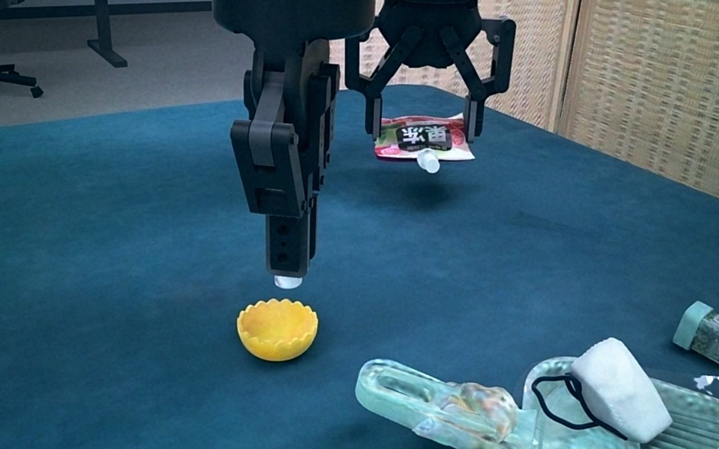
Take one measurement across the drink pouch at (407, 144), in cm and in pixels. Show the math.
Real size: about 7.8 cm
Edge pixels: (375, 147), (465, 141)
Size in pixels = sqrt((465 - 375)^2 + (147 - 141)^2) = 90 px
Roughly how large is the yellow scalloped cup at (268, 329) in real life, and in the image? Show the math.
Real size: about 4.5 cm
Edge pixels: (237, 329), (316, 329)
Size in pixels = 316 - 237 = 79 px
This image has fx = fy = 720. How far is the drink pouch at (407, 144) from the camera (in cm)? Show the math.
Distance = focal length * real size / size in pixels = 720 * 7.8 / 90 = 62.4 cm
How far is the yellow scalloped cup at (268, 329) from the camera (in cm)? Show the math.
Distance = focal length * real size / size in pixels = 720 * 4.5 / 79 = 41.0 cm
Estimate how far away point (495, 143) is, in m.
0.804
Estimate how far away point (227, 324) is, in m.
0.449
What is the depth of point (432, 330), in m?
0.455
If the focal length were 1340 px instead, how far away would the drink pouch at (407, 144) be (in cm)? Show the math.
Distance = focal length * real size / size in pixels = 1340 * 7.8 / 90 = 116.1 cm
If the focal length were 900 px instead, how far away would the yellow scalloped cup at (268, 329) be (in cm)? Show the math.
Distance = focal length * real size / size in pixels = 900 * 4.5 / 79 = 51.3 cm
